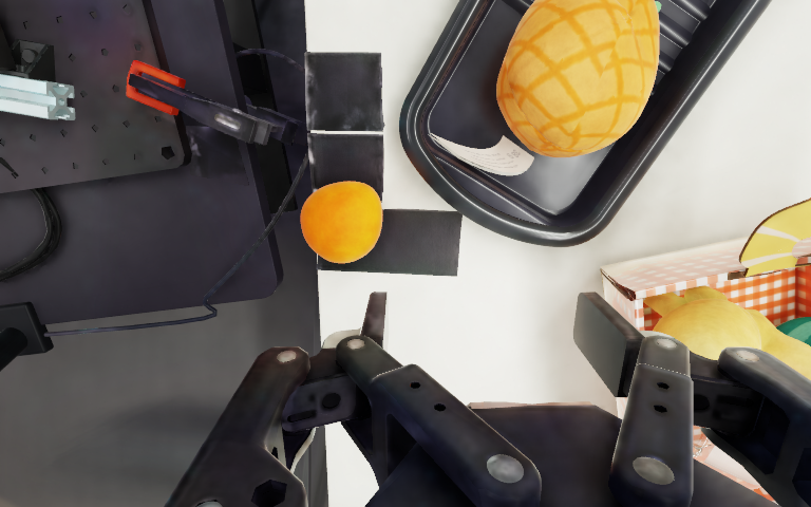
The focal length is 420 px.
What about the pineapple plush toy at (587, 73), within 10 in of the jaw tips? yes
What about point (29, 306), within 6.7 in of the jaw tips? no
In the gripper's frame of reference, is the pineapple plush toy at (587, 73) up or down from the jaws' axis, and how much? 3.6 in up
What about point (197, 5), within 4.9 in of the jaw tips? no
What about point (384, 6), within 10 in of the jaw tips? yes
